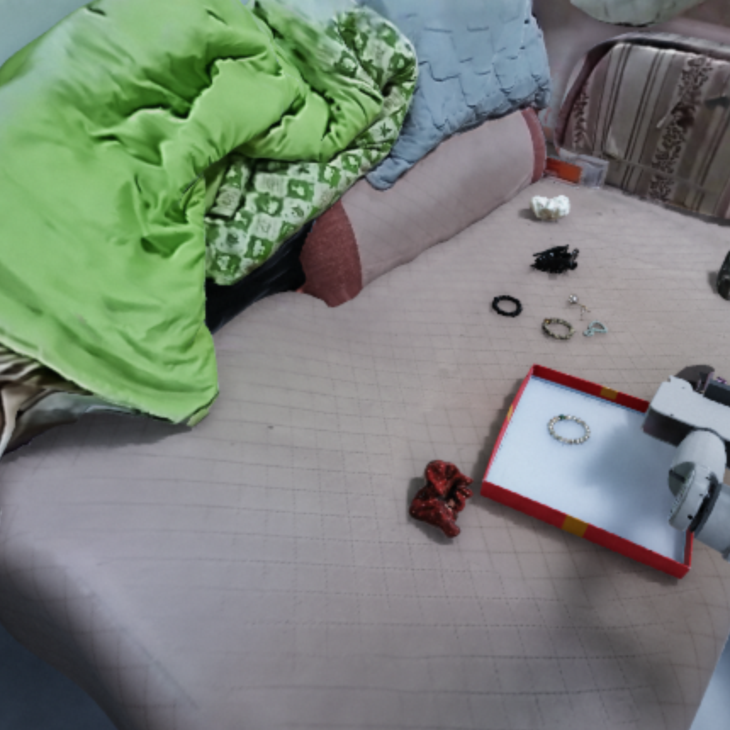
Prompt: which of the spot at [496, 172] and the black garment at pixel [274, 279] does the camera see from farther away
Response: The spot at [496, 172]

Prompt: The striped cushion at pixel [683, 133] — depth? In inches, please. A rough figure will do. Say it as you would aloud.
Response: Fifty-six inches

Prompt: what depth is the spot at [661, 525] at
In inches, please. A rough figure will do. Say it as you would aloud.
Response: Thirty-four inches

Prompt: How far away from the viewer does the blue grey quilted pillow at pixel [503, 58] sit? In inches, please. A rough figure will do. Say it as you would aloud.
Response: Fifty-three inches

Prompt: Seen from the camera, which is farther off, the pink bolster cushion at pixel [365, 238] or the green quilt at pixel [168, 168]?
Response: The pink bolster cushion

